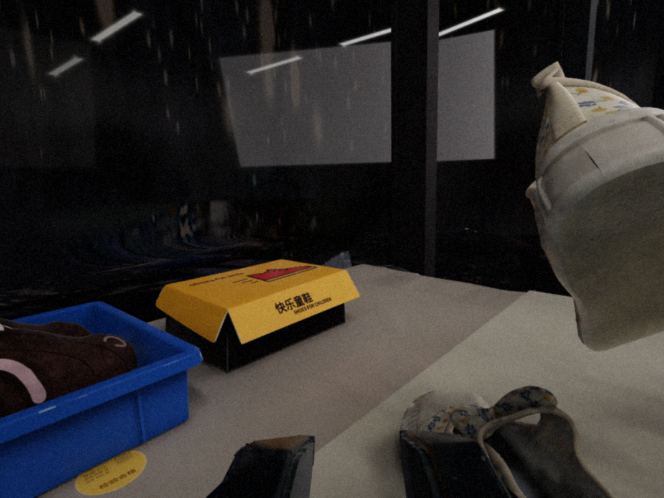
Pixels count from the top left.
<question>How far is the yellow box at (224, 333) to the shoe at (643, 180) in inches? Return JSON.</question>
<answer>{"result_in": 15.6}</answer>
<question>If I drew a straight line from point (84, 322) to point (428, 443), how long would it be in inches? Return JSON.</question>
<answer>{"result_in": 21.0}</answer>
<question>Which has more distance from the camera: the yellow box at (224, 333) or the shoe at (643, 180)? Return JSON.</question>
<answer>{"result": "yellow box"}</answer>
<question>Could you estimate how far point (590, 431) is from the camera in inches? Return JSON.</question>
<answer>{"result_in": 12.1}</answer>
<question>How far is point (84, 322) from me, looking through this camera in inches? Return JSON.</question>
<answer>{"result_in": 19.1}</answer>
<question>At what distance from the camera does point (158, 370) appear in inches? Return JSON.</question>
<answer>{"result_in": 12.4}</answer>
<question>is point (166, 340) further away than 10 in from cam
Return JSON.</question>
<answer>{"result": true}</answer>
